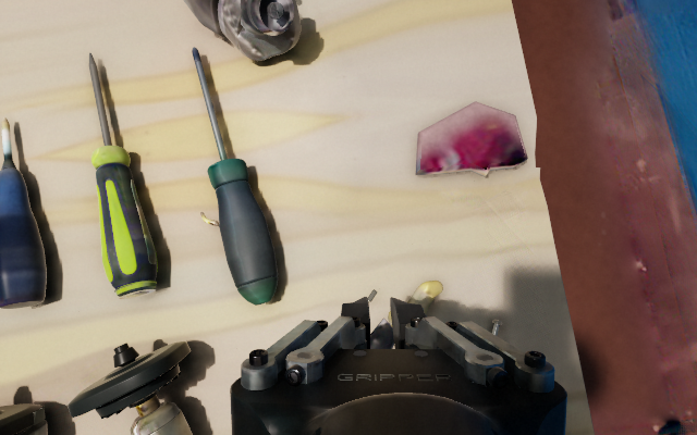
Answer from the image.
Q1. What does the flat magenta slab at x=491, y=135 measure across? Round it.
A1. 6 centimeters

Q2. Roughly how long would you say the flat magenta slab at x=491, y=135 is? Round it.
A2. 8 centimeters

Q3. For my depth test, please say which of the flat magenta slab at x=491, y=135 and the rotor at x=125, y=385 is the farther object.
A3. the flat magenta slab

